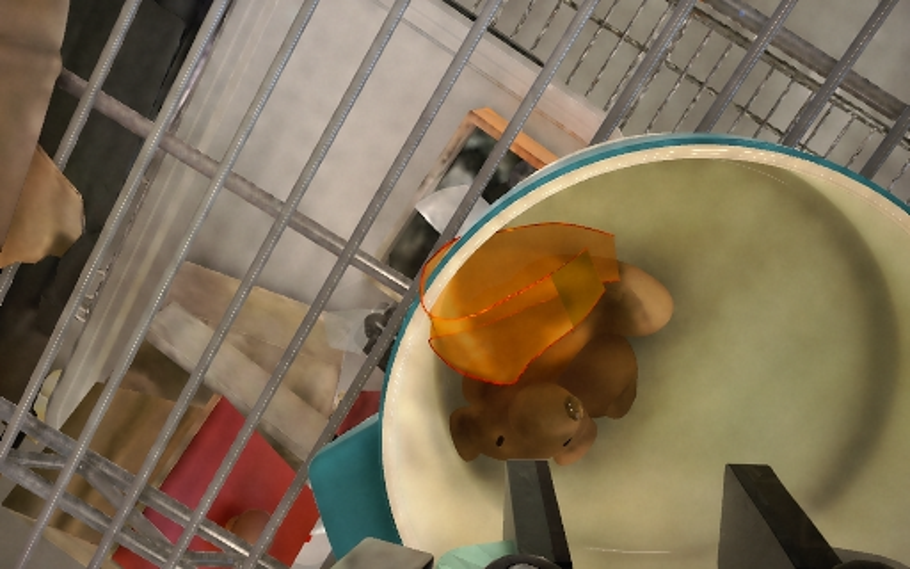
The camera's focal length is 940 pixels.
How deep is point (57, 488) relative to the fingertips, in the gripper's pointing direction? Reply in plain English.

Looking down the gripper's axis, the fingertips are behind point (57, 488) by 101mm.

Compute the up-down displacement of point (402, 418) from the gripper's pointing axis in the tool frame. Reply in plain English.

In end-effector coordinates, the vertical delta from the gripper's pointing axis to point (402, 418) is 4mm up.

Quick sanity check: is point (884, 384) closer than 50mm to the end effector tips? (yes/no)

no

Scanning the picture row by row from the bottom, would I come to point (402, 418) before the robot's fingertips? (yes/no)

No.

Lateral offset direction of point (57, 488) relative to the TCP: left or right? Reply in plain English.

To reach point (57, 488), the hand has to go left.

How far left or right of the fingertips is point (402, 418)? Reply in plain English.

The left/right gap between the gripper fingers and point (402, 418) measures 43mm to the left.

